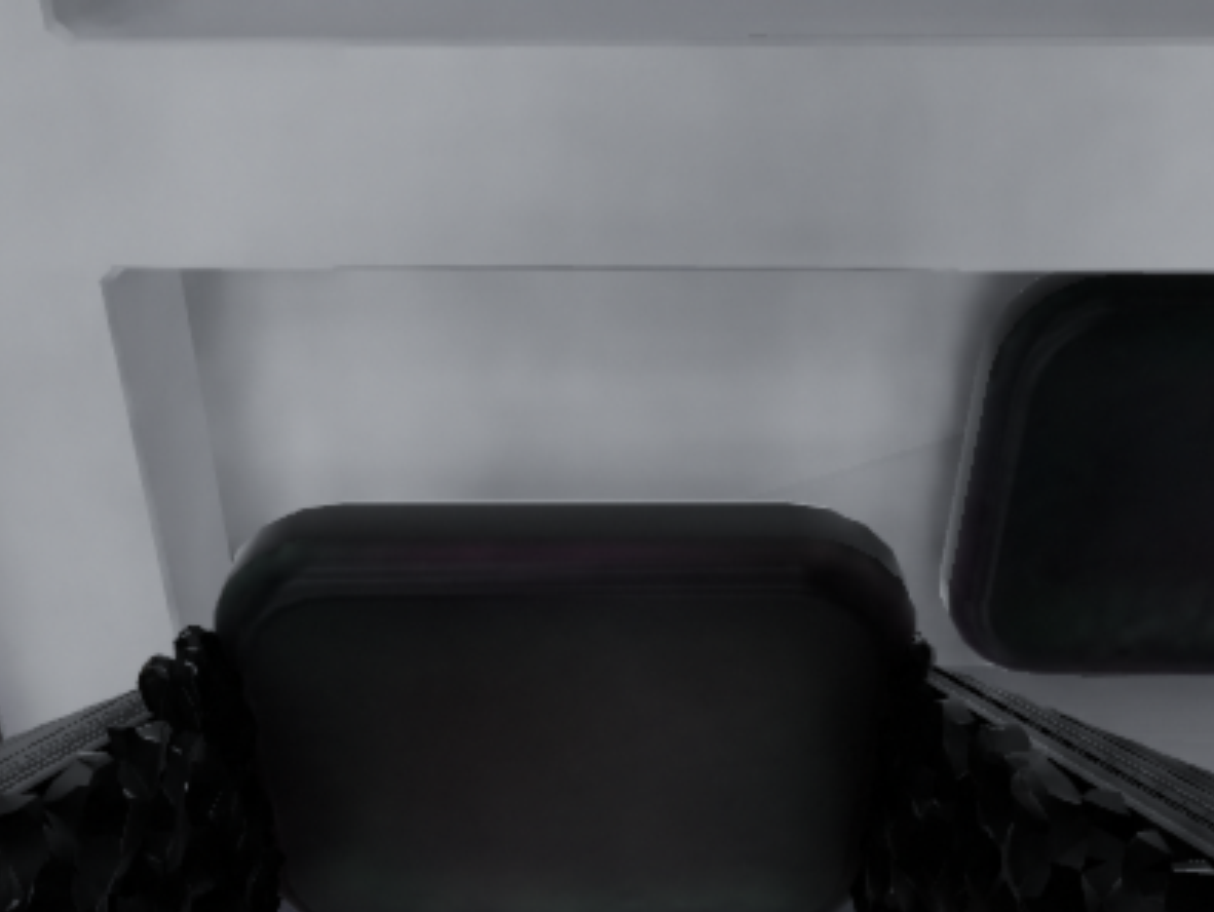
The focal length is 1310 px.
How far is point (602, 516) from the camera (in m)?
0.082
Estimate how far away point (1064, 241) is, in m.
0.092
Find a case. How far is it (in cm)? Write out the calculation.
Location: (534, 685)
Opposite edges: (255, 720), (877, 720)
Size in pixels = 877 - 255 = 622 px
Actual size ≈ 4.1 cm
Depth = focal length * actual size / size in pixels = 1310 * 4.1 / 622 = 8.6 cm
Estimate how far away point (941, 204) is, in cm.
9.0
